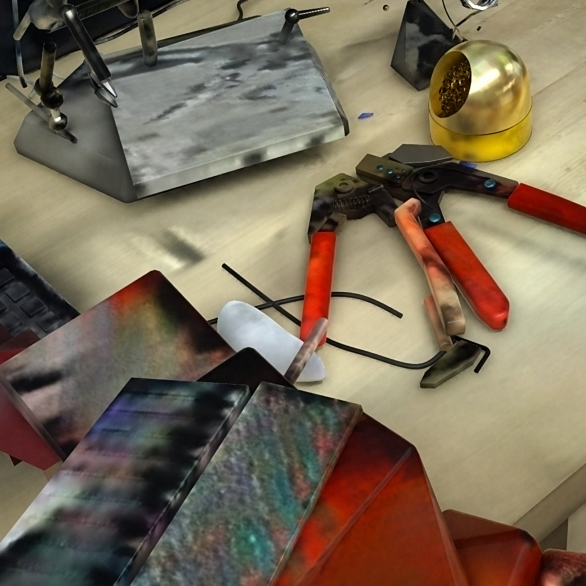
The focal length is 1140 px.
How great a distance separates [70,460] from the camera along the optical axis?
41.4cm

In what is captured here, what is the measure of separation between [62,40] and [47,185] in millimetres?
159

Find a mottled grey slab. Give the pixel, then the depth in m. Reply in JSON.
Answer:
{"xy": [171, 130], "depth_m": 0.749}

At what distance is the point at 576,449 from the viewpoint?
0.58 metres

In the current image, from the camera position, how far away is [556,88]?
78.6 centimetres

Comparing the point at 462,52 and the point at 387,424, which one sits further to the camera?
the point at 462,52

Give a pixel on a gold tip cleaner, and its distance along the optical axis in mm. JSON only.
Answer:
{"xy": [491, 107], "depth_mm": 713}

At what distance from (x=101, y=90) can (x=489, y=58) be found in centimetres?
24.0

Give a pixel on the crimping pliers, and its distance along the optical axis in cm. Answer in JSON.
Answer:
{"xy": [352, 202], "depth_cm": 71.9}

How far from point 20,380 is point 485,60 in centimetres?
37.9

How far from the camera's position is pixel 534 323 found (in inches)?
25.16

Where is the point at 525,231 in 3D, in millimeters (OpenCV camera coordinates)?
(141, -37, 691)

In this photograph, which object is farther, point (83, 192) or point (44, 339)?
point (83, 192)

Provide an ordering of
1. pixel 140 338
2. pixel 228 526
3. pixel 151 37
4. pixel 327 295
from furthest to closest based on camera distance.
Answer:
pixel 151 37, pixel 327 295, pixel 140 338, pixel 228 526

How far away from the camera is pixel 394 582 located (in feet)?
1.30

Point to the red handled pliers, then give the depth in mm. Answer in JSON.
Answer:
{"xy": [464, 262], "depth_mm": 661}

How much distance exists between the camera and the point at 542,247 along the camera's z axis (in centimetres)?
68.0

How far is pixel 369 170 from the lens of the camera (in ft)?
2.40

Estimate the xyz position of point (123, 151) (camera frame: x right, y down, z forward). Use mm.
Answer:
(-109, -92, 741)

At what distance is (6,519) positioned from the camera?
0.59 meters

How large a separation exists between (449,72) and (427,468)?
0.925 ft
